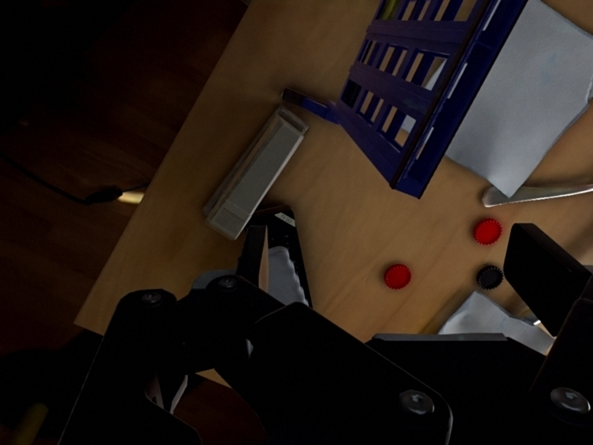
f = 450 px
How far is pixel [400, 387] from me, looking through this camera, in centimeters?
Somewhere near 7.7 cm.

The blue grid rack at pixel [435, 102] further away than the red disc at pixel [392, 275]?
no

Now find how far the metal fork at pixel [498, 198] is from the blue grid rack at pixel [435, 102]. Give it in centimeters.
Close to 34.1 cm.

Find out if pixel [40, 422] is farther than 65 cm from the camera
yes

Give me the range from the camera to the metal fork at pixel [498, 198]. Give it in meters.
Roughly 0.512 m.

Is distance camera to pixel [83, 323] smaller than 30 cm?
no

